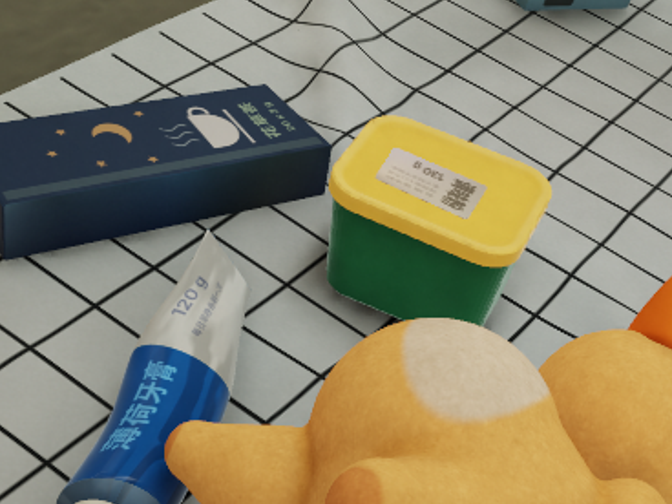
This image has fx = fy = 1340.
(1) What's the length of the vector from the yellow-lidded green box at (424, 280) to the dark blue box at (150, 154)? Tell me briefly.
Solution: Best guess: 13.8 centimeters.
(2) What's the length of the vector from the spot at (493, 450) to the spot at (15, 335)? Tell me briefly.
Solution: Best guess: 22.8 centimeters.
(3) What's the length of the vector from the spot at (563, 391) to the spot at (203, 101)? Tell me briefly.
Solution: Best guess: 26.1 centimeters.
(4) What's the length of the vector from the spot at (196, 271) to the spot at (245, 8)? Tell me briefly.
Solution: Best guess: 28.0 centimeters.
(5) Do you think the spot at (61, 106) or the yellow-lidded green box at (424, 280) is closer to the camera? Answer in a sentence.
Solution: That's the yellow-lidded green box at (424, 280).
